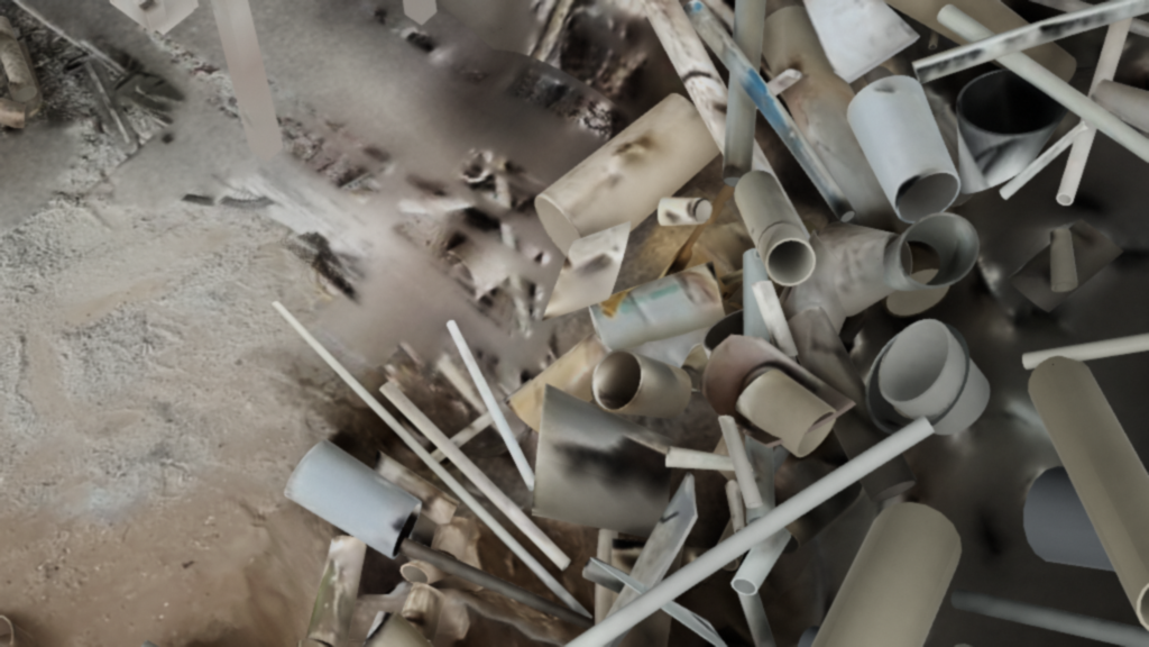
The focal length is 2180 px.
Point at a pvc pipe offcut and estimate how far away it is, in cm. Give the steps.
Pixel: (458, 456)
Edge pixels: (383, 384), (567, 566)
Span in the image = √((567 − 383)² + (566 − 384)²) = 259 px
Actual span ≈ 36.5 cm
Depth = focal length × actual span / span in the image = 2180 × 36.5 / 259 = 307.2 cm
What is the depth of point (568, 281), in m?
2.904
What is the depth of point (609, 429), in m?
2.835
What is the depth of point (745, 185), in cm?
289.3
